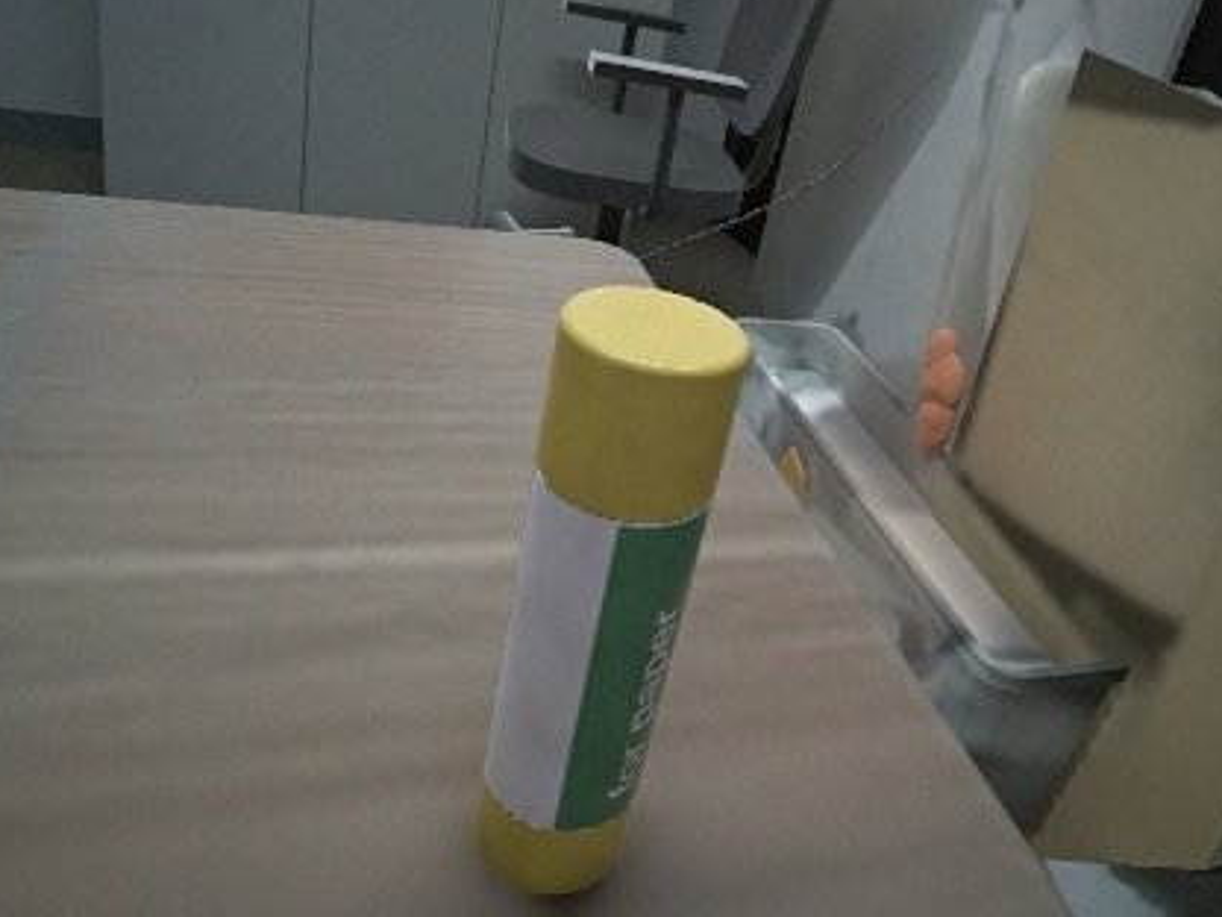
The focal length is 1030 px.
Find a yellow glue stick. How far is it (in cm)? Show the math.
Location: (577, 700)
Opposite edges: (500, 672), (660, 702)
Apparent span = sqrt((660 - 500)^2 + (702 - 672)^2) = 163 px
True span: about 2.6 cm
Depth = focal length * true span / apparent span = 1030 * 2.6 / 163 = 16.4 cm
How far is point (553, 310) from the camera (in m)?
0.382
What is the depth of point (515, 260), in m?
0.416
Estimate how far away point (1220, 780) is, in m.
0.961
